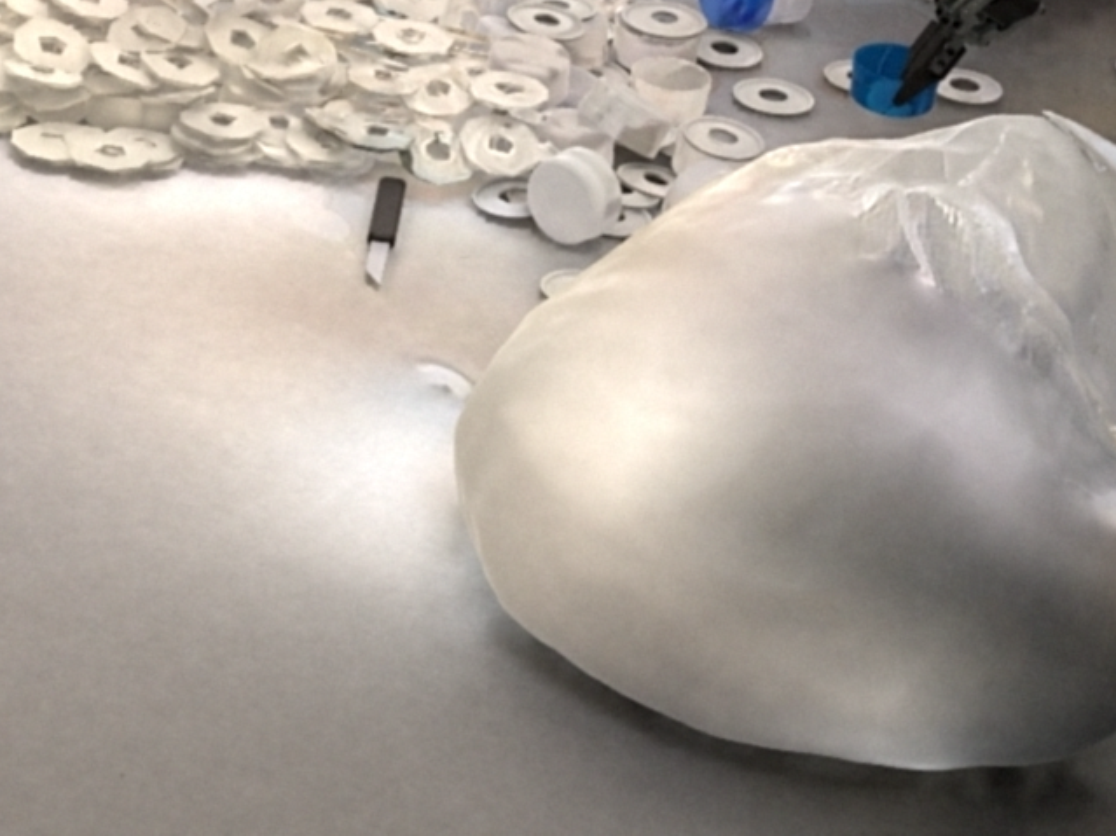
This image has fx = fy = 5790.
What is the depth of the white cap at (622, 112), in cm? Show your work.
Physical span ~ 5.9 cm
Edge pixels: (588, 90), (663, 140)
Span in the image = sqrt((663 - 588)**2 + (140 - 90)**2) = 90 px
Depth = focal length * physical span / span in the image = 5790 * 5.9 / 90 = 379.6 cm
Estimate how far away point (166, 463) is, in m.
3.37
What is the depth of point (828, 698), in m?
3.11
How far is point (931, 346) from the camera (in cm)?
328.0
